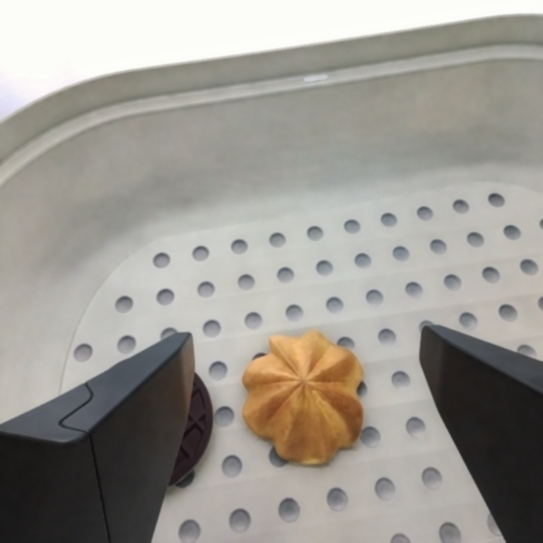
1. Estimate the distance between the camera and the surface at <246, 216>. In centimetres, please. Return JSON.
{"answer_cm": 18.6}
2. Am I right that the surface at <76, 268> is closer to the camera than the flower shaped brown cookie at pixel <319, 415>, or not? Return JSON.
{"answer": false}
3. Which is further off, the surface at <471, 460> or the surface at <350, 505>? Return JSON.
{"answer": "surface at <350, 505>"}
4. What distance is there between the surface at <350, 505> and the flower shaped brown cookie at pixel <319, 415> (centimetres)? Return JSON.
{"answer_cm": 3.1}
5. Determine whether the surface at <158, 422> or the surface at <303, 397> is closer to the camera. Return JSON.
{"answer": "surface at <158, 422>"}
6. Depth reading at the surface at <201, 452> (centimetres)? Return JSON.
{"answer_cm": 14.0}
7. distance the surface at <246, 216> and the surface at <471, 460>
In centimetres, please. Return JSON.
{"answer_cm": 12.7}
